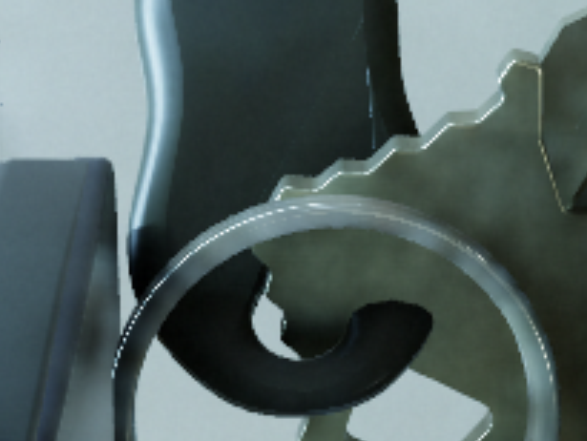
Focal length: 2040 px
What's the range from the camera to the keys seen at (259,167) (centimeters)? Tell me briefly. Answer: The estimated depth of the keys seen at (259,167) from the camera is 11.6 cm.
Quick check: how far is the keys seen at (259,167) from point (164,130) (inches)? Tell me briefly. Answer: The straight-line distance between the keys seen at (259,167) and point (164,130) is 0.2 in.
